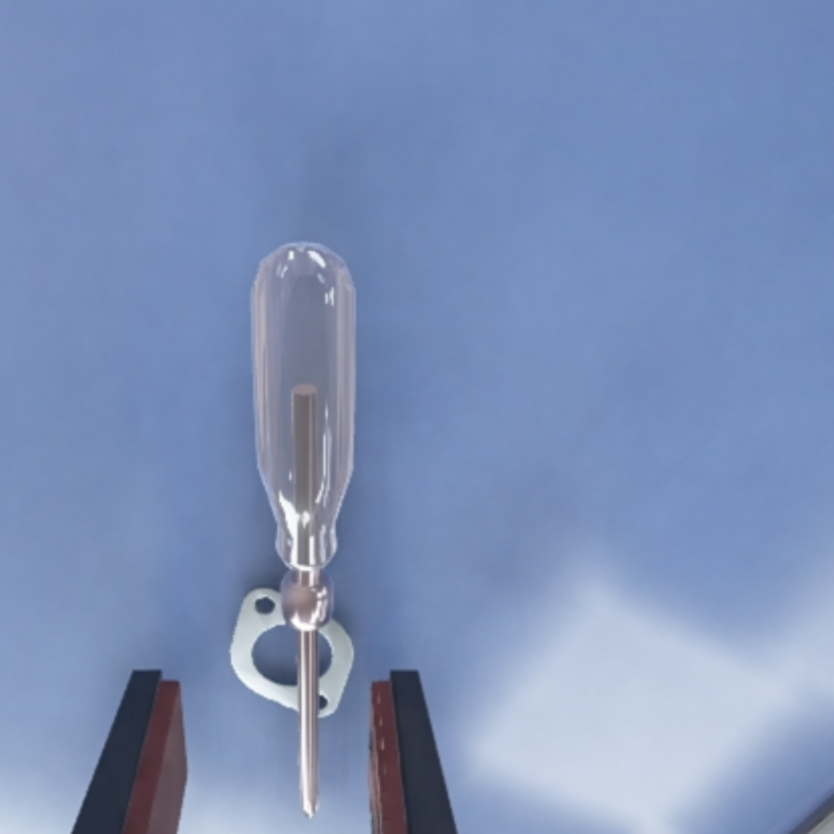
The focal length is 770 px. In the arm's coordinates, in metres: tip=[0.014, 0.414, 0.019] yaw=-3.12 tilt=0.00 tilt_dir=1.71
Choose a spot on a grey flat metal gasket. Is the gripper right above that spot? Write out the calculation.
Grey flat metal gasket: pixel (260, 682)
Spot straight below the gripper: (279, 685)
Offset right in the image ≈ -0.003 m
Offset up in the image ≈ 0.001 m
Image right, in the arm's axes = (cos(yaw), sin(yaw)) = (cos(-3.12), sin(-3.12)) = (-1.000, -0.022)
Image up, in the arm's axes = (-sin(yaw), cos(yaw)) = (0.022, -1.000)
Move = offset right × image right + offset up × image up = -0.003 × (-1.000, -0.022) + 0.001 × (0.022, -1.000) = (0.003, -0.001) m
Target = tip + move = (0.014, 0.414) + (0.003, -0.001) = (0.017, 0.413) m
Distance to move = √(0.003² + (-0.001)²) = 0.003 m
Lined up (within 0.02 m)? 0.003 < 0.02, so yes
